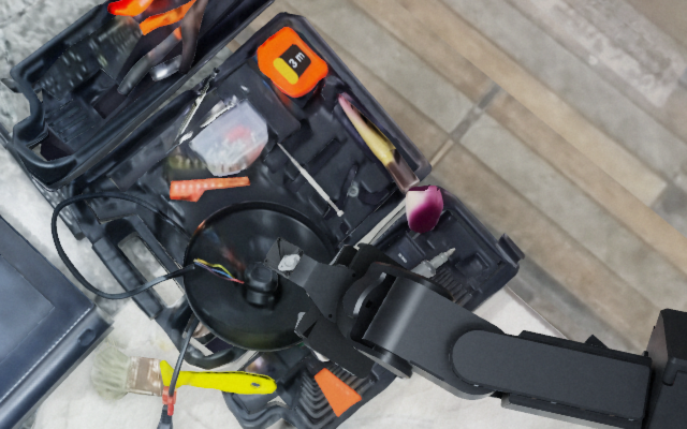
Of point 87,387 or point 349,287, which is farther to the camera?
point 87,387

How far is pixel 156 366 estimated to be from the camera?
3.806ft

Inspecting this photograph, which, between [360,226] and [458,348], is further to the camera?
[360,226]

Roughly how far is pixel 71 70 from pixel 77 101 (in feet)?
0.11

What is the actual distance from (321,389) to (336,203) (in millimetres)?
199

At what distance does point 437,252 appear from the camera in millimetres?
1193

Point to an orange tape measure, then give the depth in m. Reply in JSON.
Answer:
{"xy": [298, 79], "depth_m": 1.211}

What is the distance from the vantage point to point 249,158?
1200 mm

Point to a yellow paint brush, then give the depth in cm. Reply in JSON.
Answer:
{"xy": [113, 374], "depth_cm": 116.7}

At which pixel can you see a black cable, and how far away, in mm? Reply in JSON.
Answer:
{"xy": [61, 254], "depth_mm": 1146}

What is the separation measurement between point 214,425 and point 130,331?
0.430 ft

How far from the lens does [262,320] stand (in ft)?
3.71

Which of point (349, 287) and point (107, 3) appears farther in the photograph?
point (107, 3)

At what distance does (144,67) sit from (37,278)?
24.6 centimetres

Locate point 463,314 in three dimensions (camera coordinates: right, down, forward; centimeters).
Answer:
(9.2, 7.7, 87.7)

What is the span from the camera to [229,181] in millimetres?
1190

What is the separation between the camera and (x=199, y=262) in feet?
3.69

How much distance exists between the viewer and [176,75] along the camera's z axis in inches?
47.38

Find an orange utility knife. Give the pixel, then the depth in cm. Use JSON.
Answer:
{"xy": [188, 188], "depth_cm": 118.5}

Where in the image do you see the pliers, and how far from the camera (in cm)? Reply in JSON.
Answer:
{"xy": [176, 64], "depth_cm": 119.5}

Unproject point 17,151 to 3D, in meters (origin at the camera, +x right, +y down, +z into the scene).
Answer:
(-0.336, -0.065, 1.175)

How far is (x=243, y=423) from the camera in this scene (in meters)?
1.15
